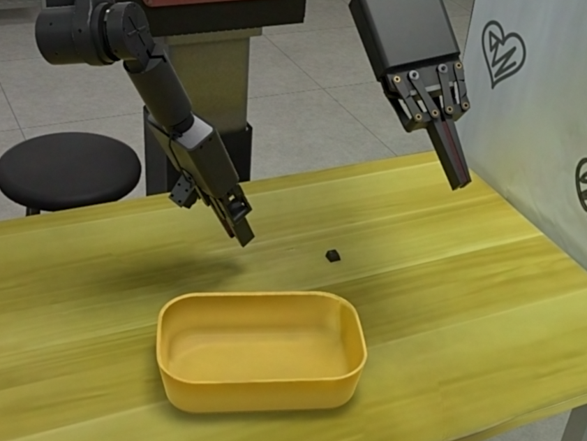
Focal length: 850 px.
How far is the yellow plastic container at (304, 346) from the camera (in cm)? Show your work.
Physical size ≈ 24.7 cm
Opposite edges: (156, 354), (366, 349)
Apparent size = √((366 − 156)² + (354 − 349)²) = 210 px
Depth = focal length × physical size / apparent size = 850 × 24.7 / 210 = 100.0 cm
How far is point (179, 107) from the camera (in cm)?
95.2
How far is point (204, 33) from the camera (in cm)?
134.6
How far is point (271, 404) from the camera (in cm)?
97.8
